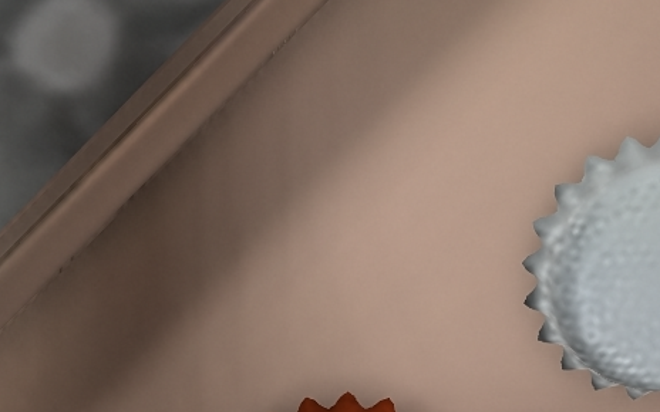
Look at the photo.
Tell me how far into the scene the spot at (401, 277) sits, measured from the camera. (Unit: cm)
Approximately 14.4 cm.
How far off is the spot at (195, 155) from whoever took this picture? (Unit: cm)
Approximately 13.8 cm.
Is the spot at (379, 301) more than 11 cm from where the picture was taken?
Yep.
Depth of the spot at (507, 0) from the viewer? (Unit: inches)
Approximately 5.4 in.
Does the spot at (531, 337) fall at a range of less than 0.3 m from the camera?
Yep.
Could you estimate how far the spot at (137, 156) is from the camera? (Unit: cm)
Approximately 11.4 cm.
